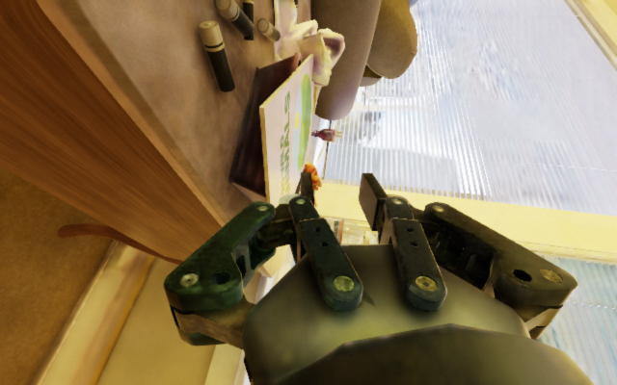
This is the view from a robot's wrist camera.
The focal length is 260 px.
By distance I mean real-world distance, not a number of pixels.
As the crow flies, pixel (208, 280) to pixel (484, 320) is 8.2cm.
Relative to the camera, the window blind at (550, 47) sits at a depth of 130.6cm.
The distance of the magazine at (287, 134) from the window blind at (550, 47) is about 177.6cm.
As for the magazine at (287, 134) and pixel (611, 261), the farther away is pixel (611, 261).
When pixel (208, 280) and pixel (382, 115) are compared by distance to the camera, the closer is pixel (208, 280).
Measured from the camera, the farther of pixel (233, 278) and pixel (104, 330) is pixel (104, 330).
